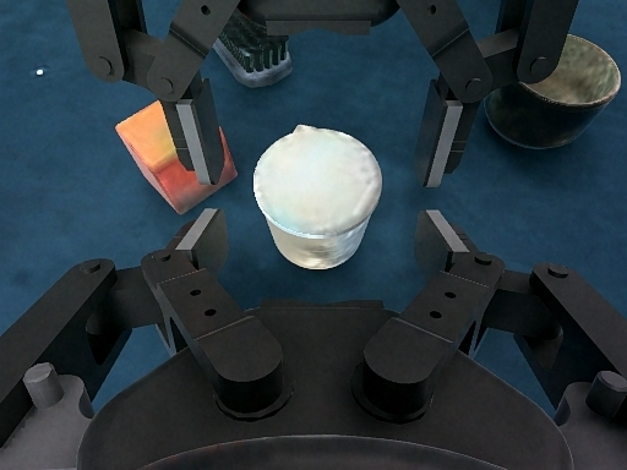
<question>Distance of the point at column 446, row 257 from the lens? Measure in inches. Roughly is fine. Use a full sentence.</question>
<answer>The camera sees the point at column 446, row 257 at a depth of 5 in.</answer>
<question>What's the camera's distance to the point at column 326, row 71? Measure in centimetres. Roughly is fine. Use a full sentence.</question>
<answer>The point at column 326, row 71 is at a depth of 25 cm.</answer>
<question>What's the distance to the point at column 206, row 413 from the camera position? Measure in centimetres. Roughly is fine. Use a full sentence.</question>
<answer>Along the camera's viewing axis, the point at column 206, row 413 is 6 cm out.</answer>
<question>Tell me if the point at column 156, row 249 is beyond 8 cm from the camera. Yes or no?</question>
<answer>Yes</answer>
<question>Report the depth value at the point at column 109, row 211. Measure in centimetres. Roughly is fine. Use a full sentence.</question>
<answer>Looking through the camera, the point at column 109, row 211 is about 21 cm away.</answer>
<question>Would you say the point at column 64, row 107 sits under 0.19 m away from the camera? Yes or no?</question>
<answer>No</answer>
